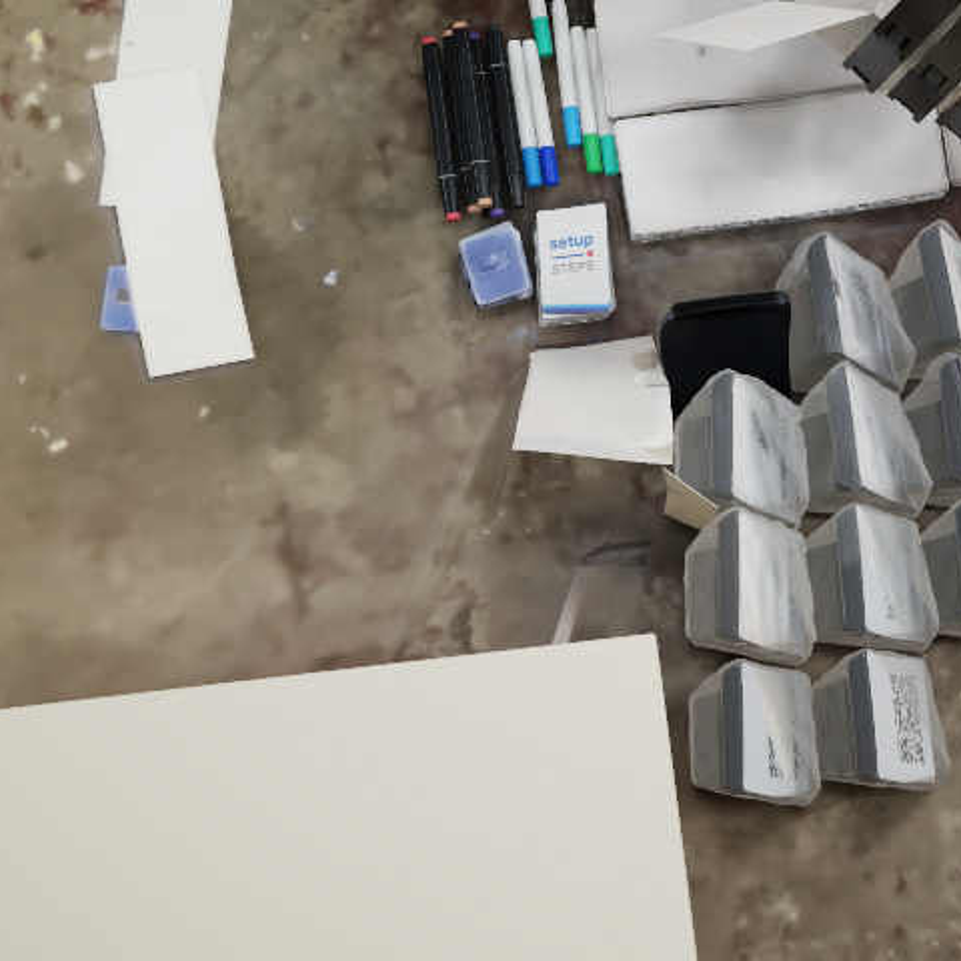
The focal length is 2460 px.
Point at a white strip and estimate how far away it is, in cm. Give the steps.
Pixel: (167, 33)
Opposite edges: (118, 60), (222, 74)
Apparent size = sqrt((222 - 118)^2 + (74 - 60)^2) = 105 px
Actual size ≈ 8.7 cm
Distance from the camera = focal length * actual size / apparent size = 2460 * 8.7 / 105 = 203.8 cm
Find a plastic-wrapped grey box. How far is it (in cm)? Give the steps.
Pixel: (875, 741)
Opposite edges: (868, 648), (887, 786)
Apparent size = sqrt((887 - 868)^2 + (786 - 648)^2) = 139 px
Actual size ≈ 10.1 cm
Distance from the camera = focal length * actual size / apparent size = 2460 * 10.1 / 139 = 178.7 cm
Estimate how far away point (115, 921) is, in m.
1.670
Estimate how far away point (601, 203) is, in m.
1.990
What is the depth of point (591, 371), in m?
1.911
